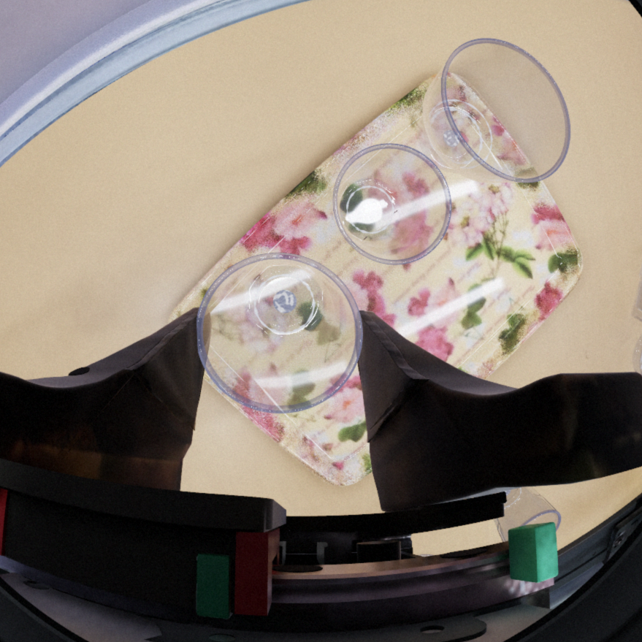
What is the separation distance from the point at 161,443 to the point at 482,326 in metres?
0.25

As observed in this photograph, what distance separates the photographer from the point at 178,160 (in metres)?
0.23

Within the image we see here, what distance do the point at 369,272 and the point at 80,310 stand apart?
23.5cm

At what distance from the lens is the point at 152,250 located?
24.2 cm

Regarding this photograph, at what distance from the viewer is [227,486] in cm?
29.9

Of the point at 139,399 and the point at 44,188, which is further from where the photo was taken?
the point at 44,188

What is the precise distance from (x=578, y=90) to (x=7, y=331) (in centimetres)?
58.8

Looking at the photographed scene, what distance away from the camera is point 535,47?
21.5 centimetres

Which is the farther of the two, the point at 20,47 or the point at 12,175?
the point at 12,175

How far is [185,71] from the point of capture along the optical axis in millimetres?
209

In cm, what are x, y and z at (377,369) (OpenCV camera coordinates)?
(1.8, 1.5, 11.1)

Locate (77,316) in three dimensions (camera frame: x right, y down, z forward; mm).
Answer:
(-202, -5, 249)

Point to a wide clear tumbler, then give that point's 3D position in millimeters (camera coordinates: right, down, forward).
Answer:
[472, 94], at (107, -157, 198)

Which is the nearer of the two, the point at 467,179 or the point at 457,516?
the point at 457,516

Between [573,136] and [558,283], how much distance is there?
0.14m

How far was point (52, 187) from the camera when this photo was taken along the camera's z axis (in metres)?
0.22

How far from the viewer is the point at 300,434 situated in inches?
11.13

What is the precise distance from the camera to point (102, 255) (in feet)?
0.79
